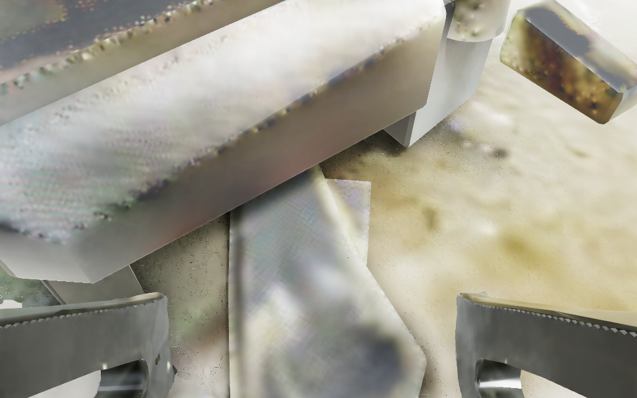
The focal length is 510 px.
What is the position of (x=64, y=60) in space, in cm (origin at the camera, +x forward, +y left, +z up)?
(7.4, 3.7, 2.0)

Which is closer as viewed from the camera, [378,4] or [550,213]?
[378,4]

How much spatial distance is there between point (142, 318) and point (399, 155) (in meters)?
0.086

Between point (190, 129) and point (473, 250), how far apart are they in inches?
2.87

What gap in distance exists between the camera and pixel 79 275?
8.7 centimetres

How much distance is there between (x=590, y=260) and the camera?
0.119 meters

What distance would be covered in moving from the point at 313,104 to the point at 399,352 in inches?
2.00

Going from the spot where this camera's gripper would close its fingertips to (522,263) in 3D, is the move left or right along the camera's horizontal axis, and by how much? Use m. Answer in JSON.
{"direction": "right", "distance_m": 0.049}

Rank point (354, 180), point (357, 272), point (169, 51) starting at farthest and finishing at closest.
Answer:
point (354, 180) → point (357, 272) → point (169, 51)

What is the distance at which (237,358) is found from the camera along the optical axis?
10.1 centimetres

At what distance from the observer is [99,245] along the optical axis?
84 millimetres

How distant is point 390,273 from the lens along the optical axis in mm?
117

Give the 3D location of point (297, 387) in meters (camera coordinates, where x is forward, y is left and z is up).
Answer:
(0.097, 0.004, -0.036)

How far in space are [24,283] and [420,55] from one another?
10.1 centimetres

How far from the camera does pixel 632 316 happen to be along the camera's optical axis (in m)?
0.050

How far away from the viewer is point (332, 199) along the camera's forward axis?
0.123 metres

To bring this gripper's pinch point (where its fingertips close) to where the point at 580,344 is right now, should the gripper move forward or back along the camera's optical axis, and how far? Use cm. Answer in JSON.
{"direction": "back", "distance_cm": 4.2}

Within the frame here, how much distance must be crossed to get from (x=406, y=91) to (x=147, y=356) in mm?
73

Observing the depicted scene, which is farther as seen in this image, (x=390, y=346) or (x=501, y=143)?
(x=501, y=143)

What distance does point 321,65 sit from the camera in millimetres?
92

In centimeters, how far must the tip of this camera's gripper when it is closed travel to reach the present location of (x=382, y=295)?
2.1

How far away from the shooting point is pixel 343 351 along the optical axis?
0.101 metres

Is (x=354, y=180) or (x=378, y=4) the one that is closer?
(x=378, y=4)

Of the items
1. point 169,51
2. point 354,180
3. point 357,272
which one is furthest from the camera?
point 354,180

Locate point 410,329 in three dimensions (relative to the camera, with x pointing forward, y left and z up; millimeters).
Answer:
(109, -20, -28)

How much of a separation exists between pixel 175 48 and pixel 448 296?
77mm

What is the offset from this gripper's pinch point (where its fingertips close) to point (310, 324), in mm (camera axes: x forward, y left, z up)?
(13, 1, -3)
